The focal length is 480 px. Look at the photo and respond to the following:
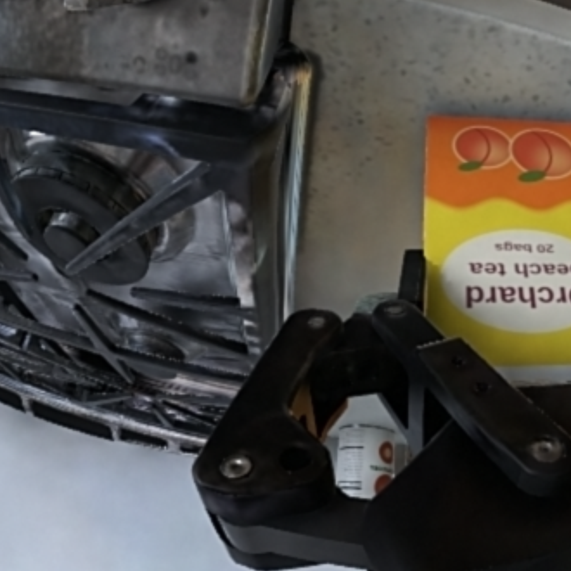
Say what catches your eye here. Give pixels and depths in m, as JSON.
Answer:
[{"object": "stovetop", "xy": [218, 135], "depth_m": 0.161}]

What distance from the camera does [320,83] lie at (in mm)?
183

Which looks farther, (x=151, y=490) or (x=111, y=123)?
(x=151, y=490)

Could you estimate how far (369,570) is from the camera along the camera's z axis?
7.4 centimetres

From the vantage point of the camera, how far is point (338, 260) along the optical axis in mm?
289

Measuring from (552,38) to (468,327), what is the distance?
0.111 meters

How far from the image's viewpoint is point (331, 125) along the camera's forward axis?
20.1 centimetres

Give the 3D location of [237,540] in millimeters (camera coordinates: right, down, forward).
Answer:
(-11, 45, 79)

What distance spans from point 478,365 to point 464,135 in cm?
11.7

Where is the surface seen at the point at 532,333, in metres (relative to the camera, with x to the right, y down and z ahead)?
(0.070, 0.016, 0.126)

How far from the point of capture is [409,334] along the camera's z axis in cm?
10.5

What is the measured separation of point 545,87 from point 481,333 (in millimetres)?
106

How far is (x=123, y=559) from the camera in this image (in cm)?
60.6

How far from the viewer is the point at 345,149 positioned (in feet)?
0.694

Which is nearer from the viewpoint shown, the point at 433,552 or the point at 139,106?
the point at 433,552

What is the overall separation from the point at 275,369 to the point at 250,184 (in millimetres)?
95

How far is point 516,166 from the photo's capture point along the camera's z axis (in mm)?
157
